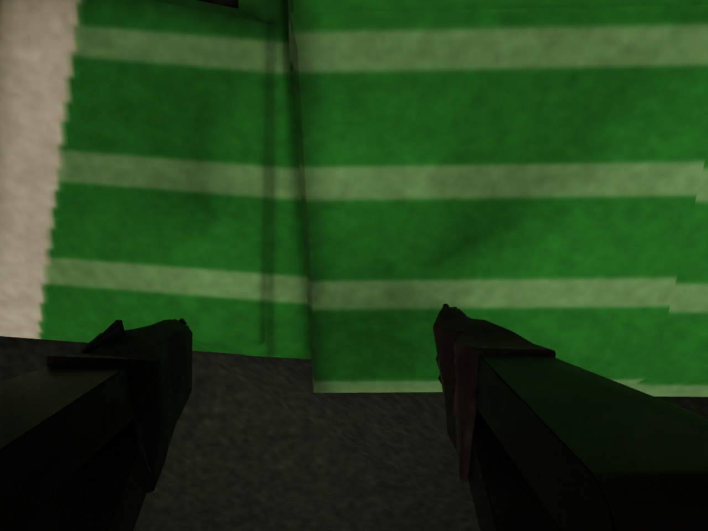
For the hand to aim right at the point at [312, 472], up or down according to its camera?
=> down
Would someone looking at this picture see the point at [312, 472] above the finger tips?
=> no
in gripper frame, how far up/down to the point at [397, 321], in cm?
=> 1.1 cm down
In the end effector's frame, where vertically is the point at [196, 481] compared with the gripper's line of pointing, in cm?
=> 7.7 cm down
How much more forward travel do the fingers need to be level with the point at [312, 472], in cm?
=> approx. 4.1 cm
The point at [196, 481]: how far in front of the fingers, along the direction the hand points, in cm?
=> approx. 4.2 cm
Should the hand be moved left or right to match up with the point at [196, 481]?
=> left
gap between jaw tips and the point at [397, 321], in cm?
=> approx. 3.0 cm
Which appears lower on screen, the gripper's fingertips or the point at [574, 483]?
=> the point at [574, 483]
